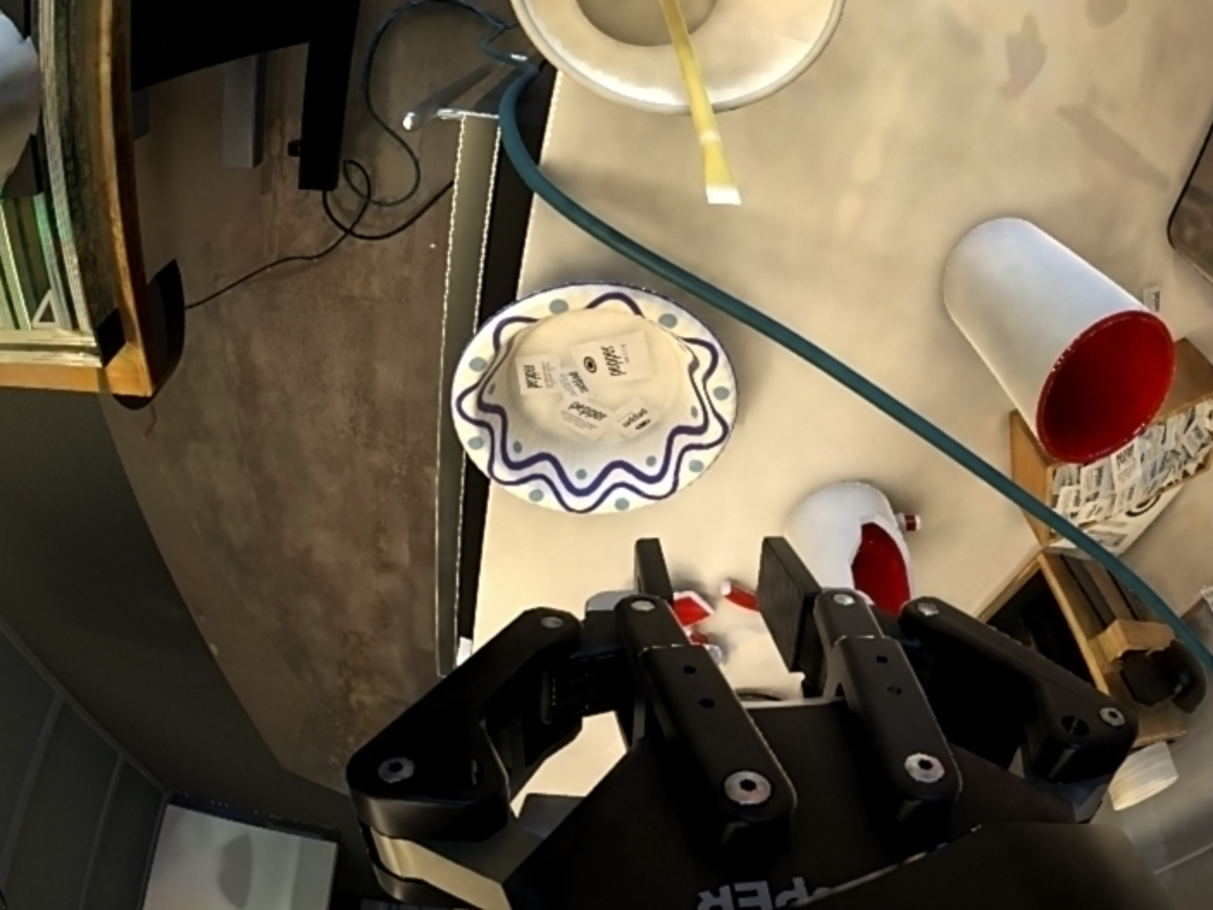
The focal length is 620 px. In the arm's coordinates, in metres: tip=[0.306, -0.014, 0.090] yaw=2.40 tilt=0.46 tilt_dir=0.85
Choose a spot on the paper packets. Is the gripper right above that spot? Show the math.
Paper packets: pixel (598, 369)
Going straight down, the gripper lands at: (661, 314)
Gap right in the image ≈ -0.028 m
Gap up in the image ≈ -0.051 m
Image right, in the arm's axes = (cos(yaw), sin(yaw)) = (cos(2.40), sin(2.40)) = (-0.737, 0.675)
Image up, in the arm's axes = (-sin(yaw), cos(yaw)) = (-0.675, -0.737)
Move = gap right * image right + gap up * image up = -0.028 * (-0.737, 0.675) + (-0.051) * (-0.675, -0.737) = (0.055, 0.019) m
New position = tip + move = (0.306, -0.014) + (0.055, 0.019) = (0.361, 0.005) m
Distance to move = sqrt(0.055^2 + 0.019^2) = 0.058 m
Lined up (within 0.02 m)? 0.058 >= 0.02, so no
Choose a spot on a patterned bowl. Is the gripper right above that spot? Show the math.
Patterned bowl: pixel (502, 452)
Going straight down, the gripper lands at: (661, 314)
Gap right in the image ≈ -0.083 m
Gap up in the image ≈ -0.091 m
Image right, in the arm's axes = (cos(yaw), sin(yaw)) = (cos(2.40), sin(2.40)) = (-0.737, 0.675)
Image up, in the arm's axes = (-sin(yaw), cos(yaw)) = (-0.675, -0.737)
Move = gap right * image right + gap up * image up = -0.083 * (-0.737, 0.675) + (-0.091) * (-0.675, -0.737) = (0.123, 0.011) m
New position = tip + move = (0.306, -0.014) + (0.123, 0.011) = (0.429, -0.003) m
Distance to move = sqrt(0.123^2 + 0.011^2) = 0.123 m
Lined up (within 0.02 m)? 0.123 >= 0.02, so no
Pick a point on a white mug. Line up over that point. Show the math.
White mug: pixel (1062, 376)
Going straight down, the gripper lands at: (661, 314)
Gap right in the image ≈ 0.224 m
Gap up in the image ≈ -0.003 m
Image right, in the arm's axes = (cos(yaw), sin(yaw)) = (cos(2.40), sin(2.40)) = (-0.737, 0.675)
Image up, in the arm's axes = (-sin(yaw), cos(yaw)) = (-0.675, -0.737)
Move = gap right * image right + gap up * image up = 0.224 * (-0.737, 0.675) + (-0.003) * (-0.675, -0.737) = (-0.163, 0.153) m
New position = tip + move = (0.306, -0.014) + (-0.163, 0.153) = (0.143, 0.139) m
Distance to move = sqrt((-0.163)^2 + 0.153^2) = 0.224 m
Already lined up (within 0.02 m)? 0.224 >= 0.02, so no
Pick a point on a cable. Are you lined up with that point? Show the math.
Cable: pixel (614, 242)
Going straight down, the gripper lands at: (661, 314)
Gap right in the image ≈ -0.022 m
Gap up in the image ≈ 0.036 m
Image right, in the arm's axes = (cos(yaw), sin(yaw)) = (cos(2.40), sin(2.40)) = (-0.737, 0.675)
Image up, in the arm's axes = (-sin(yaw), cos(yaw)) = (-0.675, -0.737)
Move = gap right * image right + gap up * image up = -0.022 * (-0.737, 0.675) + 0.036 * (-0.675, -0.737) = (-0.008, -0.041) m
New position = tip + move = (0.306, -0.014) + (-0.008, -0.041) = (0.298, -0.055) m
Distance to move = sqrt((-0.008)^2 + (-0.041)^2) = 0.042 m
Lined up (within 0.02 m)? 0.042 >= 0.02, so no
